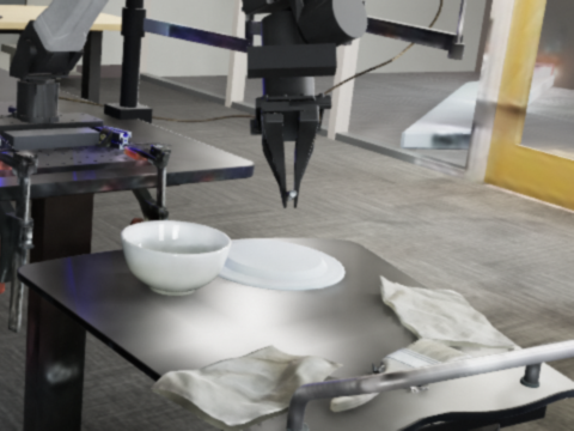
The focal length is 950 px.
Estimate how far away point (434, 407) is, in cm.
90.0
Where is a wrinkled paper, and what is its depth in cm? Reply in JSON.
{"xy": [449, 308], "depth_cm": 114.2}
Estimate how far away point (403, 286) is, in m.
1.192
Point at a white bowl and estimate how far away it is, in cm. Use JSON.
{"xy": [156, 247], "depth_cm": 118.7}
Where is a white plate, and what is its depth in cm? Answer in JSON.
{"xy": [309, 271], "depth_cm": 121.1}
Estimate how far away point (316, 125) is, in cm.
100.1
